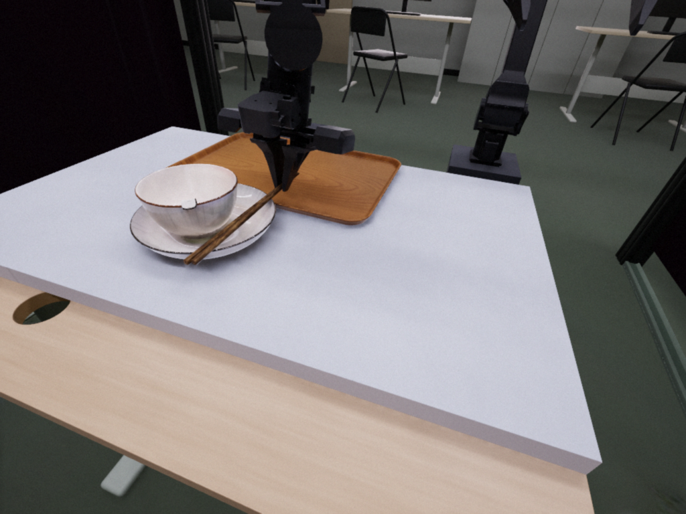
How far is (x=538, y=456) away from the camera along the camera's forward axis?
0.266 m

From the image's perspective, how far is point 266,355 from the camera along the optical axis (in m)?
0.310

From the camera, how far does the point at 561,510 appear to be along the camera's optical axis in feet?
0.794

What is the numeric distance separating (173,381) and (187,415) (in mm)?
40

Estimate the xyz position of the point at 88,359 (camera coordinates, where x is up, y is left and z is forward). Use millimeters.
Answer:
(-99, 246, 320)

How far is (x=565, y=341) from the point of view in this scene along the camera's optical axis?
334mm

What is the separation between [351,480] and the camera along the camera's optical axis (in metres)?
0.251

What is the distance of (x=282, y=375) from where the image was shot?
0.317m

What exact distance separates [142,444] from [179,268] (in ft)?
0.626

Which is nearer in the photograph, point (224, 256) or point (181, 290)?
point (181, 290)

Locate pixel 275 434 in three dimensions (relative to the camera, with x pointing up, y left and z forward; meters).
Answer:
(-0.147, 0.056, 0.274)

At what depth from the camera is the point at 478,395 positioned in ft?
0.930

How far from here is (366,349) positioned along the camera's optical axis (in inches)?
12.38

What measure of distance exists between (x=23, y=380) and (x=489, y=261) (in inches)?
20.05

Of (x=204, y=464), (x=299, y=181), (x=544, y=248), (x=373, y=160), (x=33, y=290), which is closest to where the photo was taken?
(x=204, y=464)

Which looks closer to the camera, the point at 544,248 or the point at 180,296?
the point at 180,296

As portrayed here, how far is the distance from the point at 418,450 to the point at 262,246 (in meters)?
0.290
